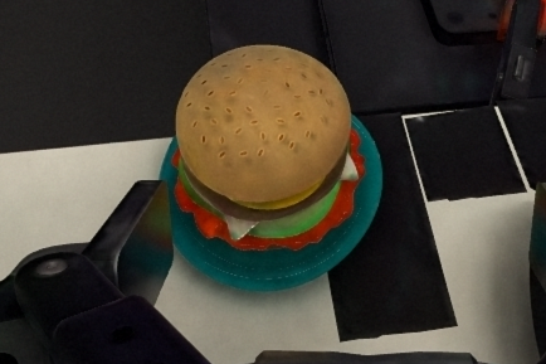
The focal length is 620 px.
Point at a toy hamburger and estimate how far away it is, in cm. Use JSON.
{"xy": [273, 142], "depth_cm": 21.4}
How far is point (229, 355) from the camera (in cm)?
24.2
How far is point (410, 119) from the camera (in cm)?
31.1
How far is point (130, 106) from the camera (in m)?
1.217
